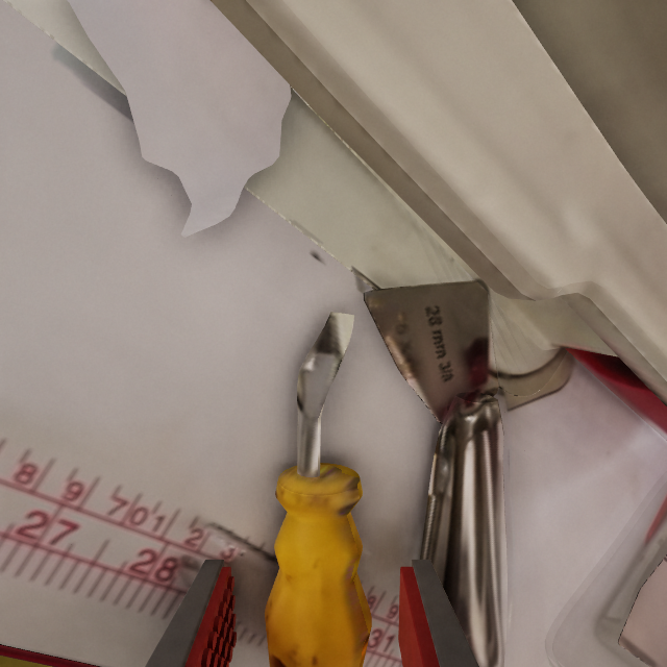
**Question:** Estimate the camera's range to the yellow stubby screwdriver at (319, 606). (in inches)
**Answer:** 4 inches

**Question:** So how far away from us is the steel binding folder attachment at (471, 475) in this picture in inches?
**Answer:** 4 inches

**Question:** So is the spot at (264, 448) further from the camera than 9 inches, would you say?
**Answer:** no

**Question:** What's the depth of the spot at (422, 589) in this frame in inches?
**Answer:** 4 inches

**Question:** What's the distance from my viewpoint to the spot at (353, 372) in inches?
**Answer:** 4 inches

